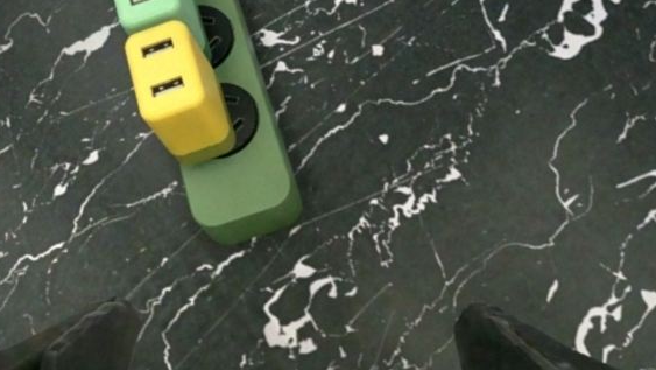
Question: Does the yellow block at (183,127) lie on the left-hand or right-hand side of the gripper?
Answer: Should be left.

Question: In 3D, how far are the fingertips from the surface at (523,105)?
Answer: My estimate: 197 millimeters.

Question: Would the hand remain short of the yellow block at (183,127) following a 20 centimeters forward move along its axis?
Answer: No.

